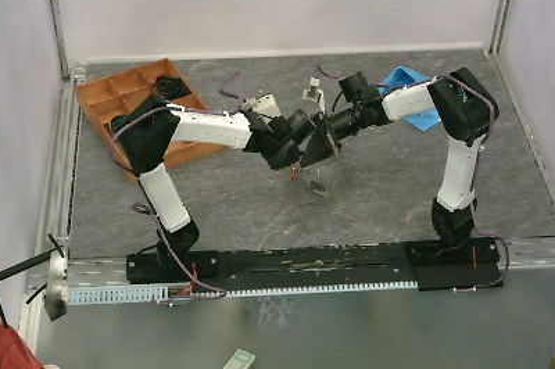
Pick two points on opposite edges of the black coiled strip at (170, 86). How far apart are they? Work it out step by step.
True size ≈ 7.5 cm
Opposite edges: (156, 91), (183, 82)
Apparent size = √((183 − 156)² + (91 − 82)²) = 28 px
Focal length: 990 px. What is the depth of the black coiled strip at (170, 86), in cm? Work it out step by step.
Distance = focal length × true size / apparent size = 990 × 7.5 / 28 = 265.2 cm
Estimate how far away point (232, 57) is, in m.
2.70
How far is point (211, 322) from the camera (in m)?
2.03
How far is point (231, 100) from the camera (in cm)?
255.7
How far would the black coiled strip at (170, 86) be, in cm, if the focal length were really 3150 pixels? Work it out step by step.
Distance = focal length × true size / apparent size = 3150 × 7.5 / 28 = 843.8 cm
